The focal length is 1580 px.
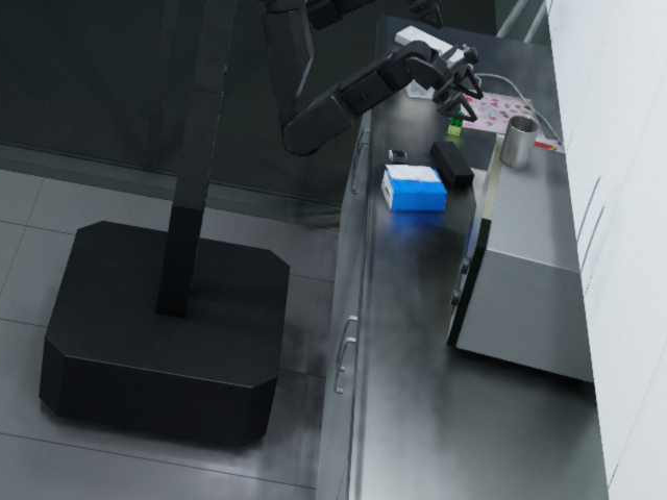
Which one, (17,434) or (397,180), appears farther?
(17,434)

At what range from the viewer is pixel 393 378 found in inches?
129.05

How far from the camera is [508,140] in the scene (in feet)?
11.260

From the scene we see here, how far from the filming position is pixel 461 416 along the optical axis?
10.570ft

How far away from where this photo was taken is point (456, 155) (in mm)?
3978

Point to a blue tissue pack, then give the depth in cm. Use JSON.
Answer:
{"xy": [399, 183], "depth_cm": 378.4}

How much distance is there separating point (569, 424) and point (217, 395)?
1.095m

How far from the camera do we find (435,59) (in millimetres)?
3439

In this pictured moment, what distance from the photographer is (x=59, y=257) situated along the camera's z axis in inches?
185.22

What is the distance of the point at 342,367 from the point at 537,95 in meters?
1.083

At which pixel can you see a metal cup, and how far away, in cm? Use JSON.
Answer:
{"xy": [526, 130], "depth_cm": 346.9}

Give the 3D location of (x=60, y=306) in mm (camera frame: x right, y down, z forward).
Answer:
(-714, 149, 4125)

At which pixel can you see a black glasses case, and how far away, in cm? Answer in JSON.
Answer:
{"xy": [460, 173], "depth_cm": 391.2}

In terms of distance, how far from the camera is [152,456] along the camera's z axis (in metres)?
4.102

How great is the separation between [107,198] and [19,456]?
1205 mm

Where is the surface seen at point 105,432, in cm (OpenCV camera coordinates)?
(-59.8, 48.1, 414.1)

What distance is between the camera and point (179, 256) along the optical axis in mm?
4065

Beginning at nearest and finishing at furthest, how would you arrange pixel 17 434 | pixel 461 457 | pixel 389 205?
pixel 461 457
pixel 389 205
pixel 17 434

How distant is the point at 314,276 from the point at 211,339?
0.793 metres
